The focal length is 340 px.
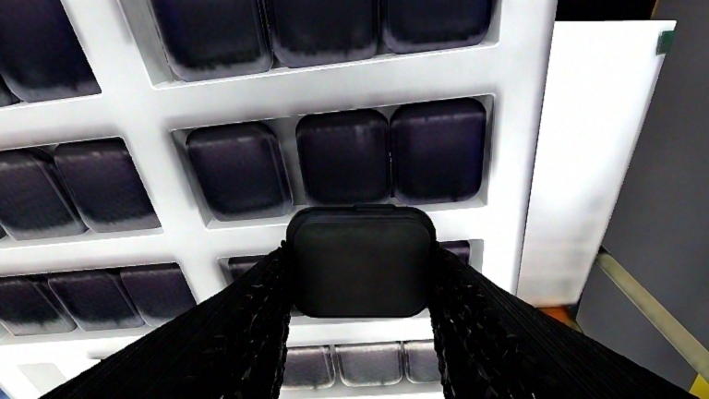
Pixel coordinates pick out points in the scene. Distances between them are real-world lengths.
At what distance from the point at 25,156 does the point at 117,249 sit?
0.052m

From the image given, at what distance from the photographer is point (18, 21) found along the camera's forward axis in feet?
0.391

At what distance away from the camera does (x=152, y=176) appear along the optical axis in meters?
0.140

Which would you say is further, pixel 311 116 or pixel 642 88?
pixel 642 88

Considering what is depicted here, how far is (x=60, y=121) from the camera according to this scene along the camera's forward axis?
12.9 centimetres

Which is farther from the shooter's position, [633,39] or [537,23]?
[633,39]

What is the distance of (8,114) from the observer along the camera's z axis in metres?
0.128

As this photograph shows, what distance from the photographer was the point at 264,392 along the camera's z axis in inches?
3.21

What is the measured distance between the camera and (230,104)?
0.413ft

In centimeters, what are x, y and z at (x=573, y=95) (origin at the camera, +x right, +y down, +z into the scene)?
(32.5, -15.4, 50.7)

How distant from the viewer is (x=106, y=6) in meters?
0.111

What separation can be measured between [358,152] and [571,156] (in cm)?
53.8

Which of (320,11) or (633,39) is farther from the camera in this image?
(633,39)

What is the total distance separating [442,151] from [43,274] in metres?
0.214

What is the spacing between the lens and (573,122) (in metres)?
0.525

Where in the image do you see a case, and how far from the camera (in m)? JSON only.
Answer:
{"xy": [352, 249], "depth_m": 0.103}

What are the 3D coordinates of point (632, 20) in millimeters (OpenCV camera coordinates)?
(379, -243, 466)

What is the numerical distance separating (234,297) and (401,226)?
0.164 feet
